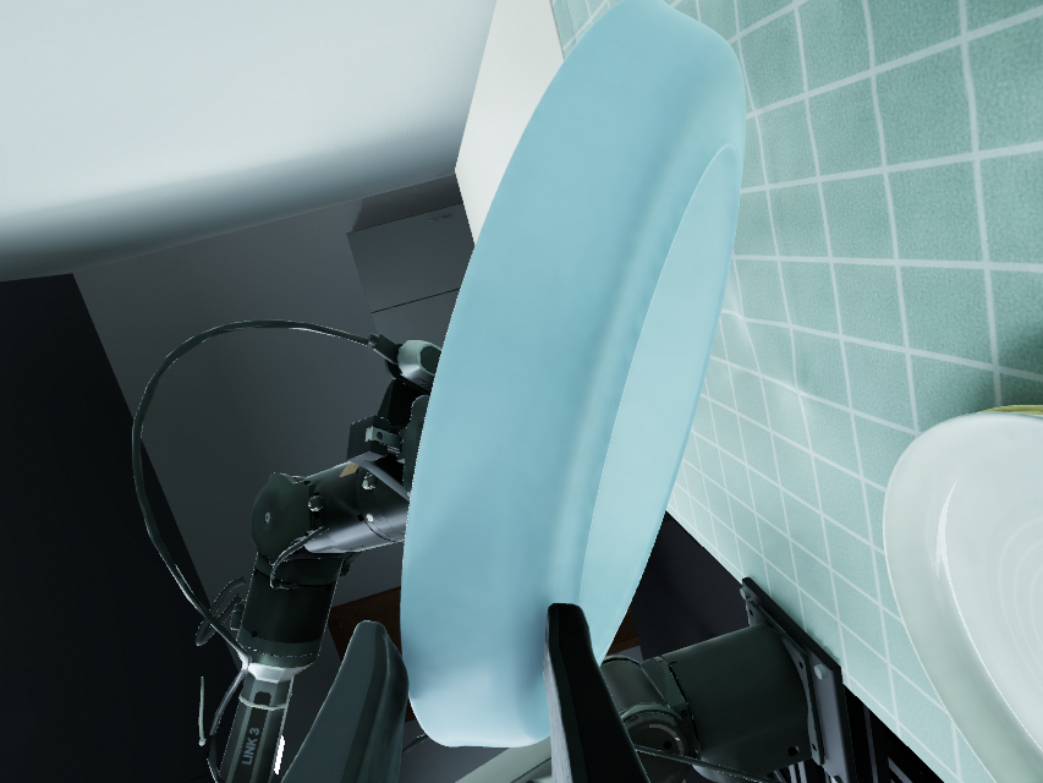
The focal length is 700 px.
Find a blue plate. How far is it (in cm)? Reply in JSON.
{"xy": [619, 126], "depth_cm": 10.9}
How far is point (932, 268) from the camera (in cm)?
28.2
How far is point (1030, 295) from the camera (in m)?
0.241
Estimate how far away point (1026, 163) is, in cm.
22.8
